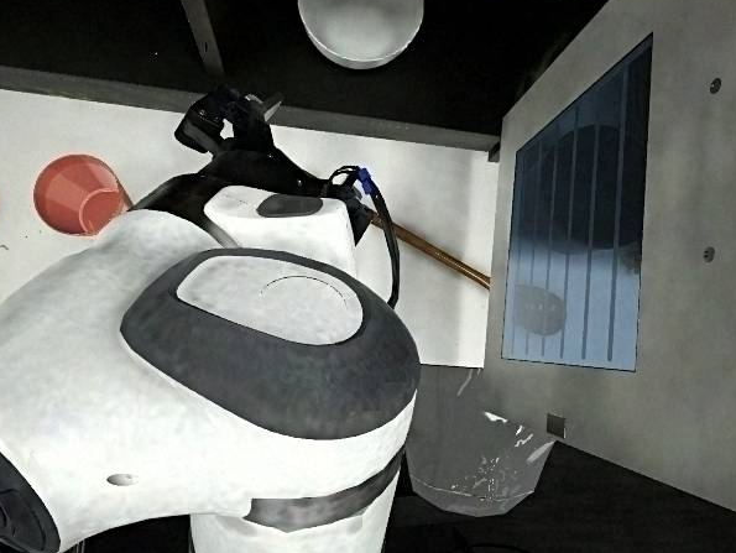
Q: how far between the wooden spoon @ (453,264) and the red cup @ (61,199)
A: 40.1 cm
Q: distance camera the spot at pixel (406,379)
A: 21.6 cm
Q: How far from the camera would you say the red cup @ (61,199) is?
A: 57.1 cm
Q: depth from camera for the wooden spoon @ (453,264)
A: 63.5 cm
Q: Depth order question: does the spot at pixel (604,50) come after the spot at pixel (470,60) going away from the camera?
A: no
